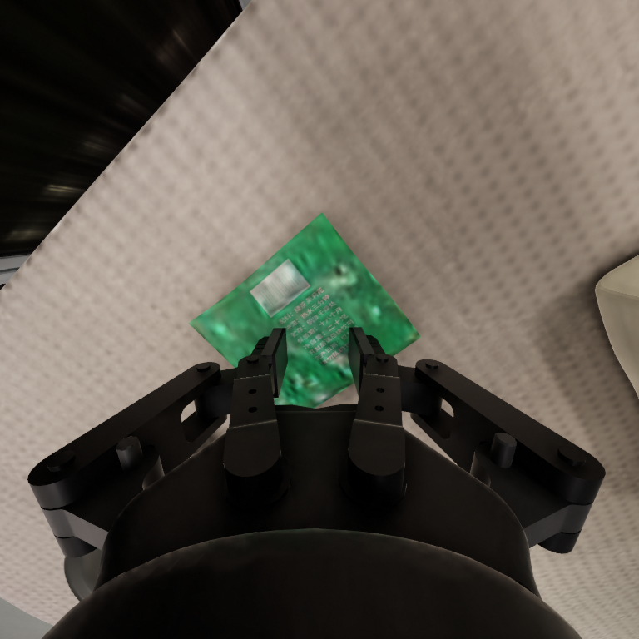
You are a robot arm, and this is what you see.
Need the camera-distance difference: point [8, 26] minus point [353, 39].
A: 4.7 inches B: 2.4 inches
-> A
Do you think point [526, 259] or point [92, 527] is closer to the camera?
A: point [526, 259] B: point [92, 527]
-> B
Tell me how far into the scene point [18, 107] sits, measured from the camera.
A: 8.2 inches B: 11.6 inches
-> B
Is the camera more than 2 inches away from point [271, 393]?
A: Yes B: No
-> A
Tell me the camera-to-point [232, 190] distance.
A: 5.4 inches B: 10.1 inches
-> A
